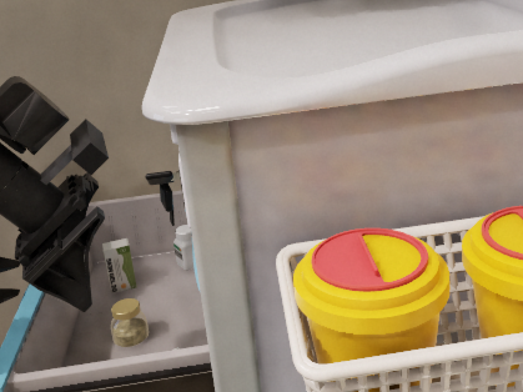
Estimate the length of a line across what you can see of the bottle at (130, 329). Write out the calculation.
Real span ≈ 4.6 cm
Opposite edges: (112, 335), (147, 325)
Span in pixels = √((147 − 112)² + (335 − 325)²) = 36 px
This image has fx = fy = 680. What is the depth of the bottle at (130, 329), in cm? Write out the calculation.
Depth = focal length × real span / span in pixels = 680 × 4.6 / 36 = 86.9 cm
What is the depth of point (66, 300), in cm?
72.8
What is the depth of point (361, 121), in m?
0.614
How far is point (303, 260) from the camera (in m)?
0.558
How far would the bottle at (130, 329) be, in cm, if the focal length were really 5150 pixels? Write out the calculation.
Depth = focal length × real span / span in pixels = 5150 × 4.6 / 36 = 658.1 cm
